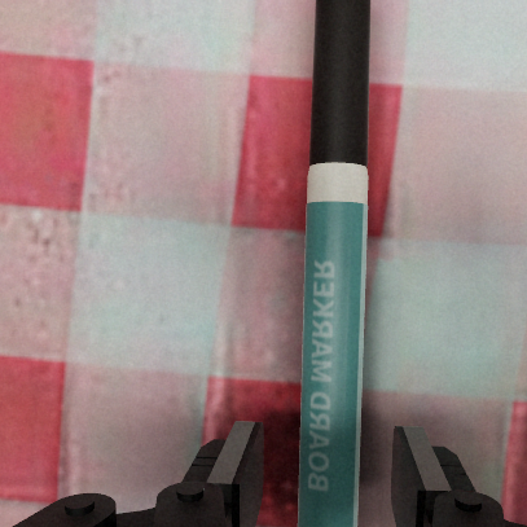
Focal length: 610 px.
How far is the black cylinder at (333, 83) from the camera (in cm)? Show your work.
Actual span ≈ 1.4 cm
Edge pixels: (312, 83), (369, 84)
Span in pixels = sqrt((369 - 312)^2 + (84 - 83)^2) = 57 px
Distance from the camera = focal length * actual span / span in pixels = 610 * 1.4 / 57 = 15.0 cm
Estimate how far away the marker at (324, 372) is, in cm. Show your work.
Actual span ≈ 1.5 cm
Edge pixels: (301, 372), (362, 374)
Span in pixels = sqrt((362 - 301)^2 + (374 - 372)^2) = 61 px
Distance from the camera = focal length * actual span / span in pixels = 610 * 1.5 / 61 = 15.0 cm
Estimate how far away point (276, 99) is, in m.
0.16
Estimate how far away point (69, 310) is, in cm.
16.8
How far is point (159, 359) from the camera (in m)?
0.17
